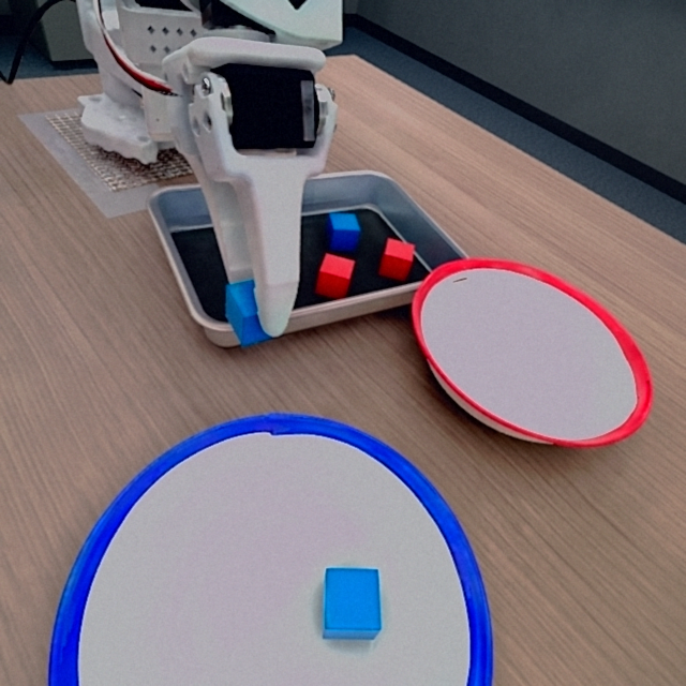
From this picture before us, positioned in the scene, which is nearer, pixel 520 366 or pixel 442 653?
pixel 442 653

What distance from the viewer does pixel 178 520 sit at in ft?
0.59

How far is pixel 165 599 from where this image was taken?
0.17 m

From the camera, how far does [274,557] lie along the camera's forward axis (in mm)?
187

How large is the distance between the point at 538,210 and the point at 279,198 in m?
0.37

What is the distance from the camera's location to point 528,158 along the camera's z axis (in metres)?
0.53

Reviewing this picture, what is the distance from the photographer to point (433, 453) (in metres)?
0.24

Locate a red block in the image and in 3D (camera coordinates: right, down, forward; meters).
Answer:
(396,254), at (0.037, -0.061, 0.317)

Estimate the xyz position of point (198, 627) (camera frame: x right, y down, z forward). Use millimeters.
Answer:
(-52, 103, 166)

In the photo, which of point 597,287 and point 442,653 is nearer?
point 442,653

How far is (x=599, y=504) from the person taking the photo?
0.24m

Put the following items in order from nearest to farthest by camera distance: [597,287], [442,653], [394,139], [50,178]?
[442,653], [50,178], [597,287], [394,139]

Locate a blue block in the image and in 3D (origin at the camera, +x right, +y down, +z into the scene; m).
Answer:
[359,622], at (0.006, 0.096, 0.158)

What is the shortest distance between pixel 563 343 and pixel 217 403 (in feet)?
0.73

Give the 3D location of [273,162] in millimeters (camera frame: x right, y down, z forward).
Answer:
(-24, -62, 158)

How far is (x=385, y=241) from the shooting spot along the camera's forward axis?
35.8cm

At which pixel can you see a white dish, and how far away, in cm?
[530,384], 28.0 cm

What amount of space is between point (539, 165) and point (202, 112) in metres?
0.48

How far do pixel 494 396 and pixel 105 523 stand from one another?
203 mm

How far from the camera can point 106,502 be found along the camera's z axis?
0.20 m
